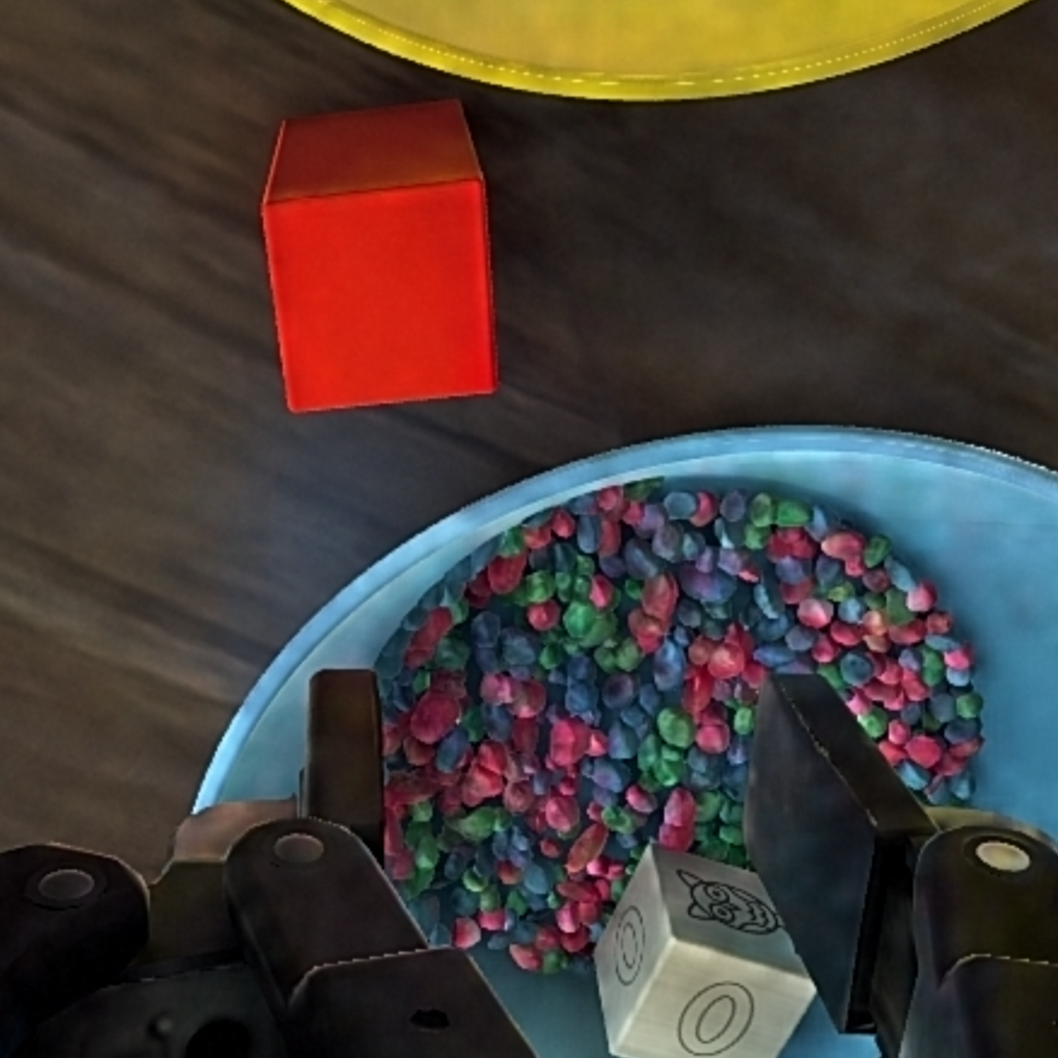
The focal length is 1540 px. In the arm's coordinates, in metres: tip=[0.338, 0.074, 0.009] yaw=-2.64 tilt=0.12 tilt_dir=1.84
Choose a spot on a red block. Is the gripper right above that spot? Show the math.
Red block: pixel (380, 245)
Going straight down, the gripper lands at: (508, 517)
Offset right in the picture ≈ -0.021 m
Offset up in the picture ≈ 0.043 m
Picture right, in the arm's axes = (cos(yaw), sin(yaw)) = (cos(-2.64), sin(-2.64)) = (-0.877, -0.481)
Picture up, in the arm's axes = (-sin(yaw), cos(yaw)) = (0.481, -0.877)
Move = offset right × picture right + offset up × picture up = -0.021 × (-0.877, -0.481) + 0.043 × (0.481, -0.877) = (0.039, -0.028) m
Target = tip + move = (0.338, 0.074) + (0.039, -0.028) = (0.377, 0.046) m
Distance to move = √(0.039² + (-0.028)²) = 0.048 m
Lined up (within 0.02 m)? 0.048 ≥ 0.02, so no
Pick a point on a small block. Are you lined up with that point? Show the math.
Small block: pixel (689, 1008)
Going straight down, the gripper lands at: (508, 517)
Offset right in the picture ≈ 0.041 m
Offset up in the picture ≈ -0.100 m
Picture right, in the arm's axes = (cos(yaw), sin(yaw)) = (cos(-2.64), sin(-2.64)) = (-0.877, -0.481)
Picture up, in the arm's axes = (-sin(yaw), cos(yaw)) = (0.481, -0.877)
Move = offset right × picture right + offset up × picture up = 0.041 × (-0.877, -0.481) + (-0.100) × (0.481, -0.877) = (-0.084, 0.068) m
Target = tip + move = (0.338, 0.074) + (-0.084, 0.068) = (0.254, 0.142) m
Distance to move = √((-0.084)² + 0.068²) = 0.108 m
Lined up (within 0.02 m)? 0.108 ≥ 0.02, so no
